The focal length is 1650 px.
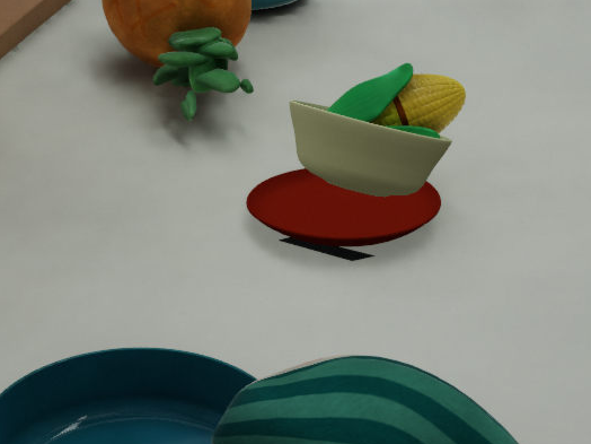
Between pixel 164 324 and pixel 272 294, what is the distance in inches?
2.16

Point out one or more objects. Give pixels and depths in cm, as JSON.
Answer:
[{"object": "small cream bowl", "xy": [356, 141], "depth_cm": 77.6}, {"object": "orange toy fruit", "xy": [173, 33], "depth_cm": 94.0}]

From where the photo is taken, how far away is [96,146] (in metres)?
0.89

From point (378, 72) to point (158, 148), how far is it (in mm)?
168

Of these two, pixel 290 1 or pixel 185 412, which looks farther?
pixel 290 1

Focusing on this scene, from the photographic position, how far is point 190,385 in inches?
25.66

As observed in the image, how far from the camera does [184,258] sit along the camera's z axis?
0.78m

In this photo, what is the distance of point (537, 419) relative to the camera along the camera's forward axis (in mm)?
660

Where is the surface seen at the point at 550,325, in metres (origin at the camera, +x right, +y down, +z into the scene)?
(0.113, 0.046, 0.726)

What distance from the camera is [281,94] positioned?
0.96 m

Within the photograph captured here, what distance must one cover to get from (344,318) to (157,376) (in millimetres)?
110

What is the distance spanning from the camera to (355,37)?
1.04 m

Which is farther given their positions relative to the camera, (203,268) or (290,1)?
(290,1)

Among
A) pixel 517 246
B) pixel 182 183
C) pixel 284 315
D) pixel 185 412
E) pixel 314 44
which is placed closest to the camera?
pixel 185 412

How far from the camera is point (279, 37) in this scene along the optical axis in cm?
104.1

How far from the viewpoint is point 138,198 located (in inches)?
32.83

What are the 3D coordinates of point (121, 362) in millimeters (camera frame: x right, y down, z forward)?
(-69, 55, 649)

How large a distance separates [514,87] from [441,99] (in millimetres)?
174
